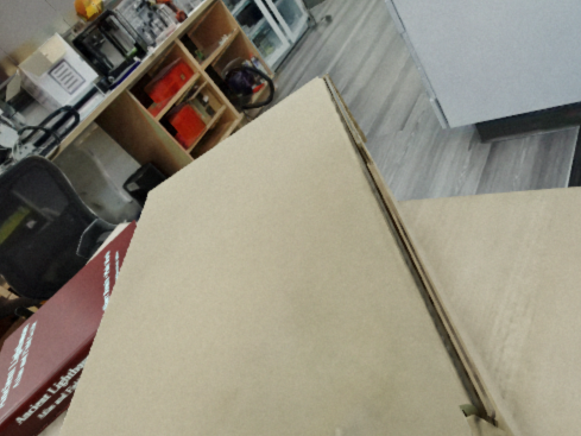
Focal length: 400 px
How do the surface at x=387, y=364 and the surface at x=473, y=278 compare, which is closer to the camera? Answer: the surface at x=387, y=364
Compute the norm of the vector from the surface at x=465, y=257 to the surface at x=245, y=326. No need to be exact. Write numbers in words. Answer: six inches
Quick one: depth of the surface at x=302, y=196? No need to be exact. Write numbers in words. Answer: nine inches
